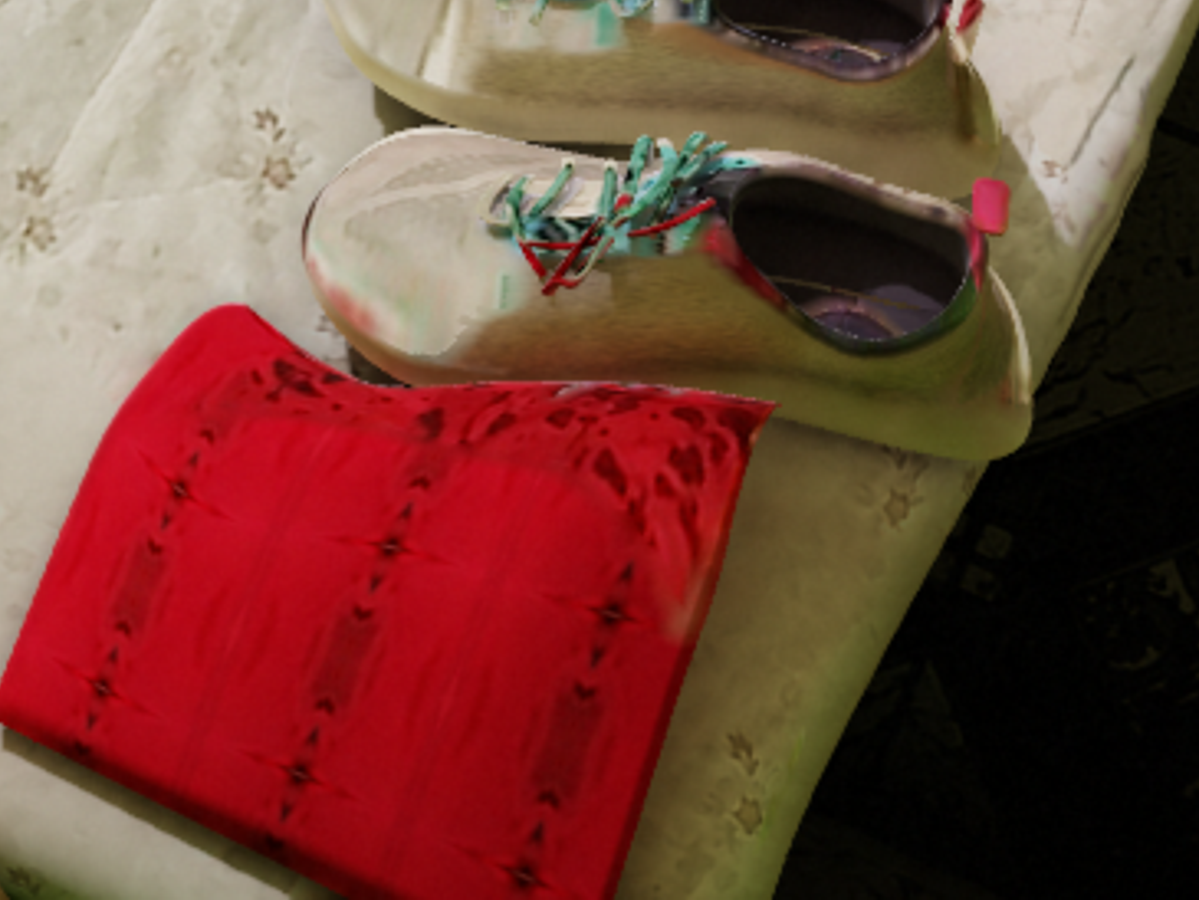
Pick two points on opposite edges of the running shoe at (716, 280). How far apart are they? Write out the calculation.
True span ≈ 30.1 cm
Edge pixels: (302, 225), (1021, 321)
Span in the image = √((1021 − 302)² + (321 − 225)²) = 725 px
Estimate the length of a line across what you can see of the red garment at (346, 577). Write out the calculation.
True span ≈ 26.6 cm
Edge pixels: (79, 487), (679, 690)
Span in the image = √((679 − 79)² + (690 − 487)²) = 633 px
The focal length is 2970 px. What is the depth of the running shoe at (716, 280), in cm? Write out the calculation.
Distance from the camera = focal length × true span / span in the image = 2970 × 30.1 / 725 = 123.3 cm
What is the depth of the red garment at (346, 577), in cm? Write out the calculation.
Distance from the camera = focal length × true span / span in the image = 2970 × 26.6 / 633 = 124.8 cm
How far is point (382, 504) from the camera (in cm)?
117.1
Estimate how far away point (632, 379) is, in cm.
122.8
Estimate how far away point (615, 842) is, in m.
1.139
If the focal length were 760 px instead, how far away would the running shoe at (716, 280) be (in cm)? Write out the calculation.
Distance from the camera = focal length × true span / span in the image = 760 × 30.1 / 725 = 31.6 cm
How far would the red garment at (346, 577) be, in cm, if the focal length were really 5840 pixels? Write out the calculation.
Distance from the camera = focal length × true span / span in the image = 5840 × 26.6 / 633 = 245.4 cm
